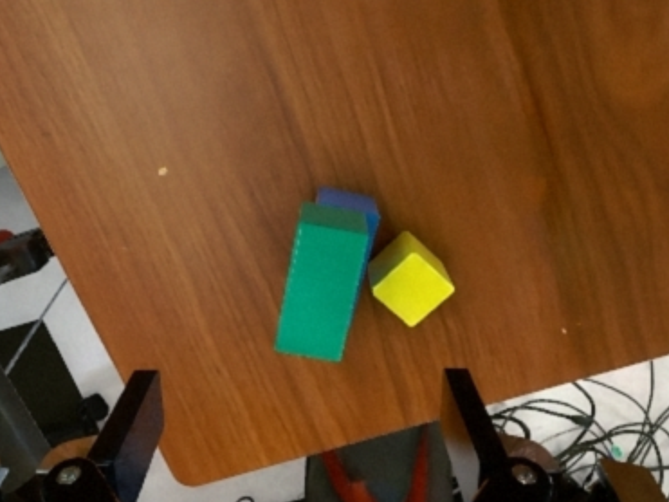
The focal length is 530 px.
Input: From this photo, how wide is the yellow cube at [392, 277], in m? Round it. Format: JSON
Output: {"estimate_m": 0.04}
